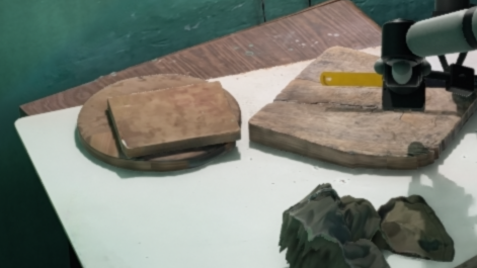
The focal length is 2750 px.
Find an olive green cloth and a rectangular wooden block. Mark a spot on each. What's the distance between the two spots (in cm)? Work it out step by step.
Olive green cloth: at (314, 236), depth ~ 407.7 cm
Rectangular wooden block: at (143, 129), depth ~ 438.5 cm
Difference across the image ~ 31.3 cm
Depth difference = 438.5 - 407.7 = 30.8 cm
Straight-line distance = sqrt(difference across the image**2 + depth difference**2) = sqrt(31.3**2 + 30.8**2) = 43.9 cm
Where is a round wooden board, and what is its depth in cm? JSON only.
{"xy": [89, 117], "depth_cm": 445.3}
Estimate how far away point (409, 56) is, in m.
4.091
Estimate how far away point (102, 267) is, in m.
4.135
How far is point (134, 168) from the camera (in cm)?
435.5
